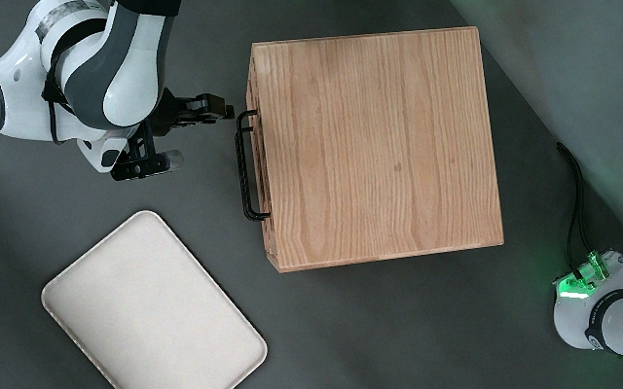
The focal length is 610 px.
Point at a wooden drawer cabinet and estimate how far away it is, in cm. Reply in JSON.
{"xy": [381, 174], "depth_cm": 90.9}
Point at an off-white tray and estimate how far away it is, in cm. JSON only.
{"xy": [181, 335], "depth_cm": 118.2}
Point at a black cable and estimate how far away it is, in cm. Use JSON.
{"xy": [567, 152], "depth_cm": 132.1}
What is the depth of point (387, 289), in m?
1.258
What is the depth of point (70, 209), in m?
1.159
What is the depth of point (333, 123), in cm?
90.3
